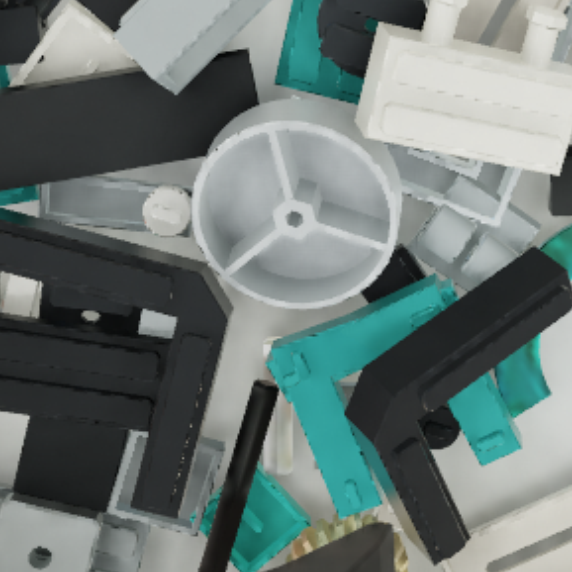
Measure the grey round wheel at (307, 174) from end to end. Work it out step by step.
Real span ~ 3.4 cm
Edges: (265, 302), (331, 105)
Span in pixels = sqrt((331 - 265)**2 + (302 - 105)**2) = 208 px
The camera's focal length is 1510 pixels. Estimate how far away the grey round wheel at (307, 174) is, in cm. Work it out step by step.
Depth = focal length * real span / span in pixels = 1510 * 3.4 / 208 = 24.7 cm
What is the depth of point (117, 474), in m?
0.255
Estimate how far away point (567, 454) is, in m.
0.271
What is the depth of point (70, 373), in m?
0.246
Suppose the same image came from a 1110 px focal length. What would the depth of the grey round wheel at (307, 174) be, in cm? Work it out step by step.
Depth = focal length * real span / span in pixels = 1110 * 3.4 / 208 = 18.1 cm
